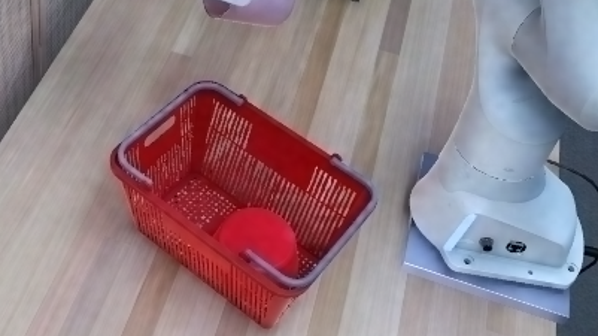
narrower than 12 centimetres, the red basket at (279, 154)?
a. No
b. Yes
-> a
